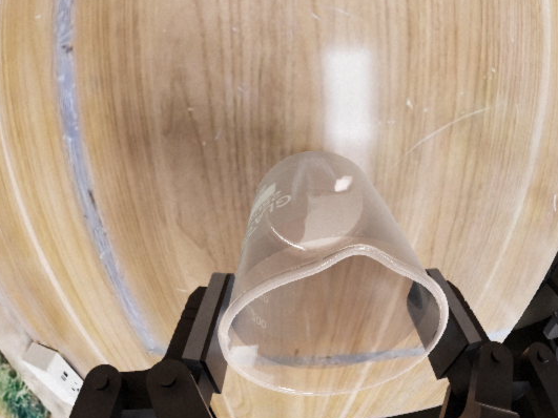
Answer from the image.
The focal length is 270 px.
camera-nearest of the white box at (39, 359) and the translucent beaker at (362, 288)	translucent beaker
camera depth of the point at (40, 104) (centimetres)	13.9
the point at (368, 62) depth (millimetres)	134
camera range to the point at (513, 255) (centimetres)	19.1
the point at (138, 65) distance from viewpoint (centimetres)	13.4
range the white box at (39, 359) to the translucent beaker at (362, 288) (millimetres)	473
